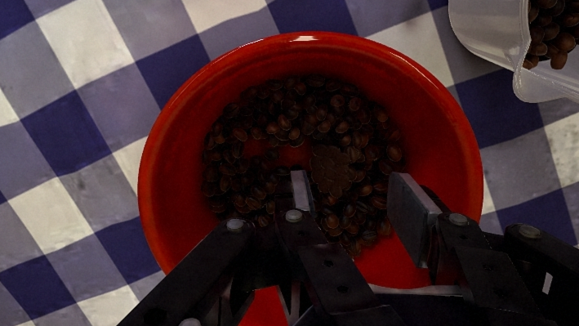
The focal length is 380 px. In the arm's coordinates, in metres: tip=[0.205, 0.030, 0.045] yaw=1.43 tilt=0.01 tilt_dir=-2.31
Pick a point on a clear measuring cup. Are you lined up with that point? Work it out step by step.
Clear measuring cup: at (474, 22)
Spot straight below the gripper: (332, 154)
Offset right in the image ≈ 0.058 m
Offset up in the image ≈ 0.071 m
Image right, in the arm's axes = (cos(yaw), sin(yaw)) = (cos(1.43), sin(1.43)) = (0.140, 0.990)
Image up, in the arm's axes = (-sin(yaw), cos(yaw)) = (-0.990, 0.140)
Move = offset right · image right + offset up · image up = 0.058 · (0.140, 0.990) + 0.071 · (-0.990, 0.140) = (-0.062, 0.067) m
Target = tip + move = (0.205, 0.030) + (-0.062, 0.067) = (0.143, 0.097) m
Distance to move = √((-0.062)² + 0.067²) = 0.091 m
Lined up (within 0.02 m)? 0.091 ≥ 0.02, so no
